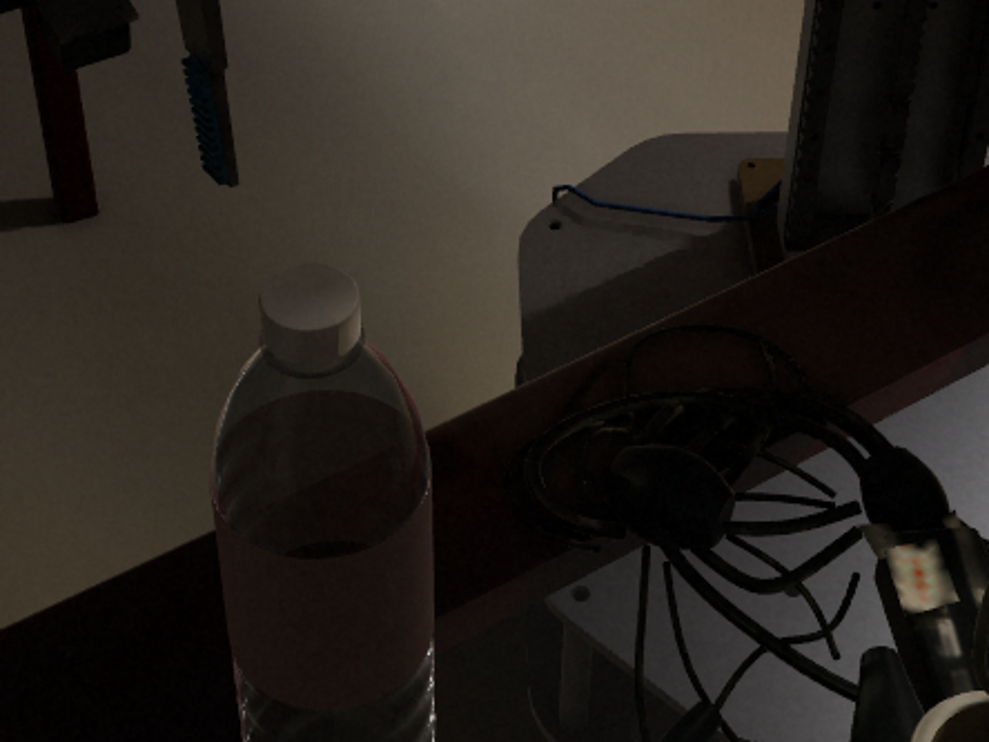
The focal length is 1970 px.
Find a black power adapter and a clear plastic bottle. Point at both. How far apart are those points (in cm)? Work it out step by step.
Black power adapter: at (909, 578), depth ≈ 78.0 cm
Clear plastic bottle: at (315, 569), depth ≈ 61.1 cm
Gap across the image ≈ 22.3 cm
Depth gap = 78.0 - 61.1 = 16.9 cm
Total distance = sqrt(gap across the image^2 + depth gap^2) = sqrt(22.3^2 + 16.9^2) = 28.0 cm
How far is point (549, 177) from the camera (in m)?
2.23
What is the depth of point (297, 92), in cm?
235.1
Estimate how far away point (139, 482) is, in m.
1.88
